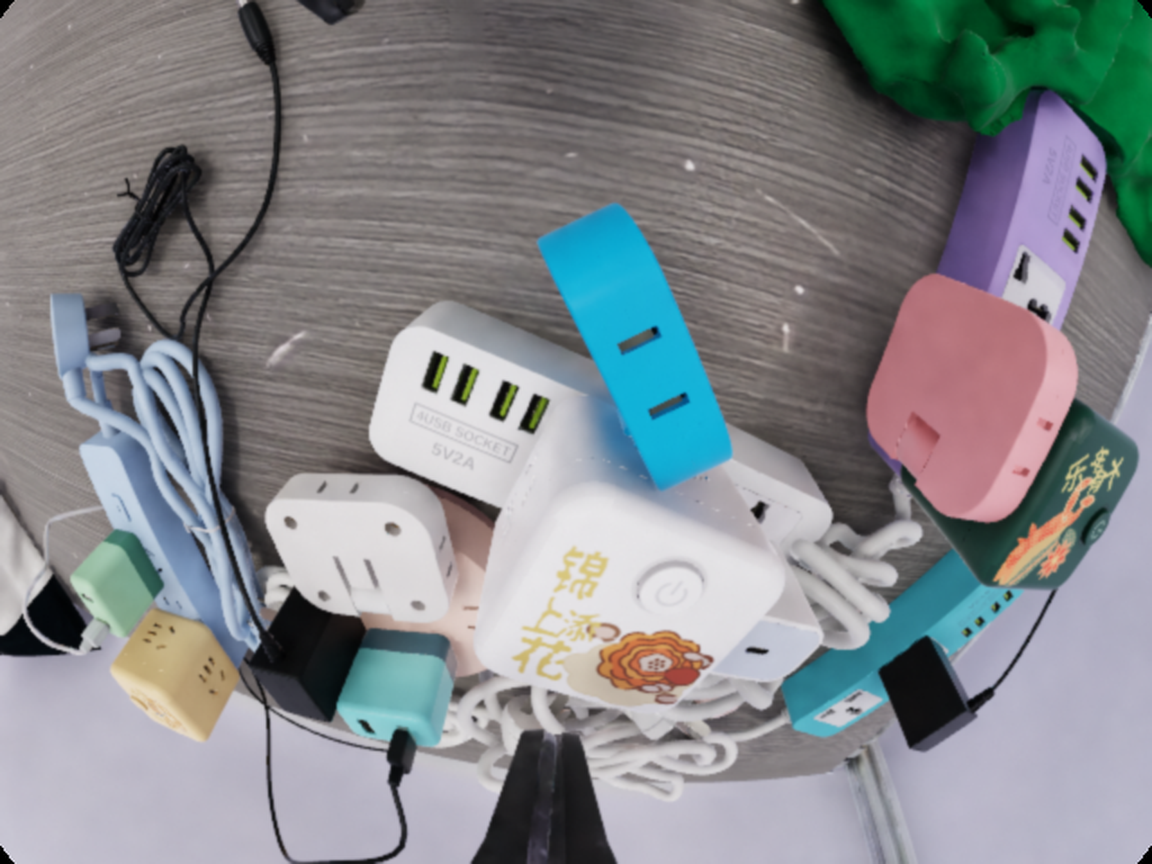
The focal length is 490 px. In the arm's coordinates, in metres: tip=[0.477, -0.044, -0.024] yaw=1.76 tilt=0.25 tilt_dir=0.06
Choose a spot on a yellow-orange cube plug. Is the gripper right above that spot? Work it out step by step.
Yellow-orange cube plug: pixel (179, 661)
Where the gripper would land: (563, 672)
Offset right in the image: about -0.216 m
Offset up in the image: about -0.101 m, after correcting for the viewing angle (in raw pixels, the point is above the landing spot)
Image right, in the arm's axes = (cos(yaw), sin(yaw)) = (cos(1.76), sin(1.76)) = (-0.188, 0.982)
Image up, in the arm's axes = (-sin(yaw), cos(yaw)) = (-0.982, -0.188)
Move = offset right * image right + offset up * image up = -0.216 * (-0.188, 0.982) + (-0.101) * (-0.982, -0.188) = (0.140, -0.193) m
New position = tip + move = (0.477, -0.044) + (0.140, -0.193) = (0.617, -0.237) m
Distance to move = sqrt(0.140^2 + (-0.193)^2) = 0.238 m
Lined up (within 0.02 m)? 0.238 >= 0.02, so no
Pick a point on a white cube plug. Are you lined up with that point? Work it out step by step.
White cube plug: pixel (584, 600)
Where the gripper would land: (563, 672)
Offset right in the image: about 0.003 m
Offset up in the image: about 0.023 m
Image right, in the arm's axes = (cos(yaw), sin(yaw)) = (cos(1.76), sin(1.76)) = (-0.188, 0.982)
Image up, in the arm's axes = (-sin(yaw), cos(yaw)) = (-0.982, -0.188)
Move = offset right * image right + offset up * image up = 0.003 * (-0.188, 0.982) + 0.023 * (-0.982, -0.188) = (-0.023, -0.001) m
New position = tip + move = (0.477, -0.044) + (-0.023, -0.001) = (0.454, -0.045) m
Distance to move = sqrt((-0.023)^2 + (-0.001)^2) = 0.023 m
Lined up (within 0.02 m)? 0.023 >= 0.02, so no
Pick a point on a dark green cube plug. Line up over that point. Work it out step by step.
Dark green cube plug: pixel (1039, 551)
Where the gripper would land: (563, 672)
Offset right in the image: about 0.130 m
Offset up in the image: about 0.026 m
Image right, in the arm's axes = (cos(yaw), sin(yaw)) = (cos(1.76), sin(1.76)) = (-0.188, 0.982)
Image up, in the arm's axes = (-sin(yaw), cos(yaw)) = (-0.982, -0.188)
Move = offset right * image right + offset up * image up = 0.130 * (-0.188, 0.982) + 0.026 * (-0.982, -0.188) = (-0.050, 0.123) m
New position = tip + move = (0.477, -0.044) + (-0.050, 0.123) = (0.427, 0.079) m
Distance to move = sqrt((-0.050)^2 + 0.123^2) = 0.133 m
Already lined up (within 0.02 m)? 0.133 >= 0.02, so no
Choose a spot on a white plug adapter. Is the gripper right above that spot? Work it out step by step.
White plug adapter: pixel (332, 544)
Where the gripper would land: (563, 672)
Offset right in the image: about -0.082 m
Offset up in the image: about -0.007 m, after correcting for the viewing angle (in raw pixels, the point is above the landing spot)
Image right, in the arm's axes = (cos(yaw), sin(yaw)) = (cos(1.76), sin(1.76)) = (-0.188, 0.982)
Image up, in the arm's axes = (-sin(yaw), cos(yaw)) = (-0.982, -0.188)
Move = offset right * image right + offset up * image up = -0.082 * (-0.188, 0.982) + (-0.007) * (-0.982, -0.188) = (0.022, -0.079) m
New position = tip + move = (0.477, -0.044) + (0.022, -0.079) = (0.499, -0.123) m
Distance to move = sqrt(0.022^2 + (-0.079)^2) = 0.082 m
Lined up (within 0.02 m)? 0.082 >= 0.02, so no
